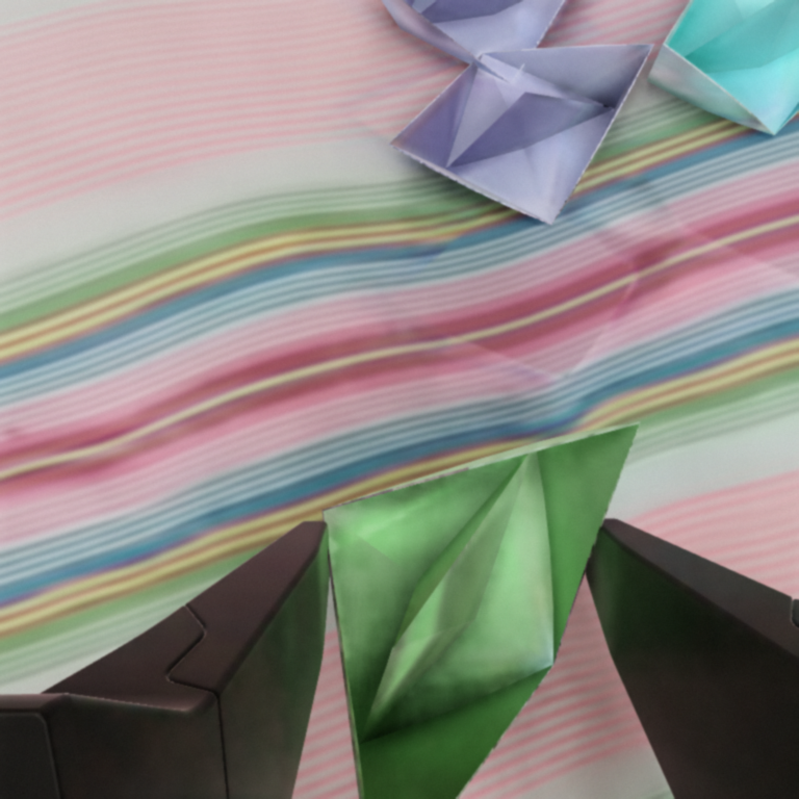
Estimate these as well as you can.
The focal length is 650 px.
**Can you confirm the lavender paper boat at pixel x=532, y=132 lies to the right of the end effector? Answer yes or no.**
yes

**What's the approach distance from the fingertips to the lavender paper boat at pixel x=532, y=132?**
0.089 meters

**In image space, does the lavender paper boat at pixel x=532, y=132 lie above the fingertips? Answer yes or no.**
yes

